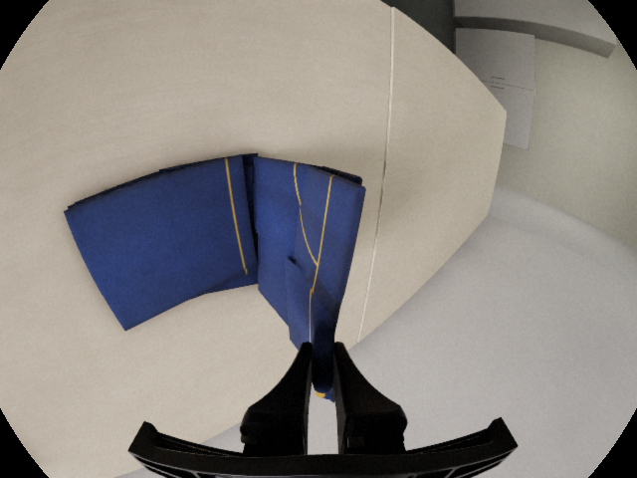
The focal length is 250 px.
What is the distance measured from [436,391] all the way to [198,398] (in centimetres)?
48.3

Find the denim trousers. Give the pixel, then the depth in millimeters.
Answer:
(175, 232), 183 millimeters

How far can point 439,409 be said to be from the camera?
0.401 m

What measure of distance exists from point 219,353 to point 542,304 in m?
1.051

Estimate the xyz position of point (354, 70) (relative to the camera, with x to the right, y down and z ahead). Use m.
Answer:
(0.046, -0.214, 0.262)

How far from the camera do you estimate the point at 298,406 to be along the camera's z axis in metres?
0.081

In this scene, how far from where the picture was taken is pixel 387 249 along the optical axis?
19.20 inches

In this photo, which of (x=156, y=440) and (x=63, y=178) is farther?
(x=63, y=178)

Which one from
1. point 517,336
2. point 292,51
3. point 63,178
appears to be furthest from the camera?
point 517,336

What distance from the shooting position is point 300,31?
0.639ft

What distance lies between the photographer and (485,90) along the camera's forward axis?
2.131ft

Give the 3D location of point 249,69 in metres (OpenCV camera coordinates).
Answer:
(-0.063, -0.155, 0.184)

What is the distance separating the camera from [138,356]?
8.06 inches

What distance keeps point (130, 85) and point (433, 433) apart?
671 mm

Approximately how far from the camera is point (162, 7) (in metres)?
0.106

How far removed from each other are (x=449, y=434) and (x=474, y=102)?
893mm

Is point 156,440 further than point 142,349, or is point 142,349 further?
point 142,349

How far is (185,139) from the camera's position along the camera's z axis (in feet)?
0.577
